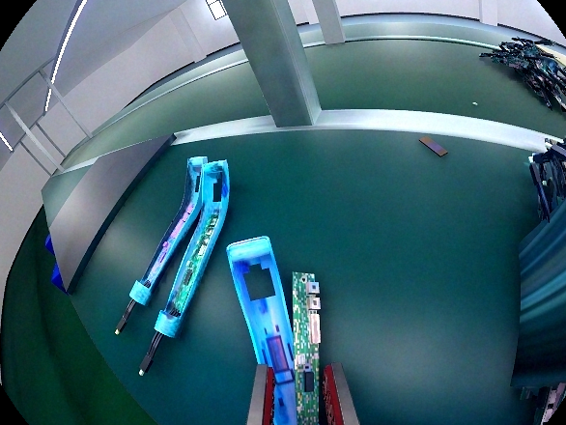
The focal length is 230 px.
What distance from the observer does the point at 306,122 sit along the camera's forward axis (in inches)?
10.20

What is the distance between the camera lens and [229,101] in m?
0.431

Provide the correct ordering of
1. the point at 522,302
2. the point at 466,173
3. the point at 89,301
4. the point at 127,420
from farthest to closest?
the point at 127,420
the point at 89,301
the point at 466,173
the point at 522,302

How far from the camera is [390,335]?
10.9cm

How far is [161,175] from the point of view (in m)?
0.324

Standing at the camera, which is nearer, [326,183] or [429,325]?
[429,325]

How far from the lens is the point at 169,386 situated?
0.126 m

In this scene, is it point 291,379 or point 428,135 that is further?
point 428,135

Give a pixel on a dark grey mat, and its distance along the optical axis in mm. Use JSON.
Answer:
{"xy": [110, 190], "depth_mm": 358}

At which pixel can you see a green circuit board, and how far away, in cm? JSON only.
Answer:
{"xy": [304, 324], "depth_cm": 11.8}

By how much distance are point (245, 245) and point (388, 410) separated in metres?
0.129

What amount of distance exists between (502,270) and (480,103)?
243mm

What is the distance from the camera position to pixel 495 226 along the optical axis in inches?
4.60

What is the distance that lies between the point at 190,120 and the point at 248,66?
12.26 inches

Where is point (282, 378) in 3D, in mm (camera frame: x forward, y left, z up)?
(110, 1, -97)

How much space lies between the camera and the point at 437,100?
22.8cm

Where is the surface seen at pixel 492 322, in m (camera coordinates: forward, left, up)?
(0.085, -0.127, -0.066)

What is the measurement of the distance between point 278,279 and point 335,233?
0.058m

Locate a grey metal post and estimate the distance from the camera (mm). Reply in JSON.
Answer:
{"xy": [271, 29], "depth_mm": 173}

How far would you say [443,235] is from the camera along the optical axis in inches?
5.17
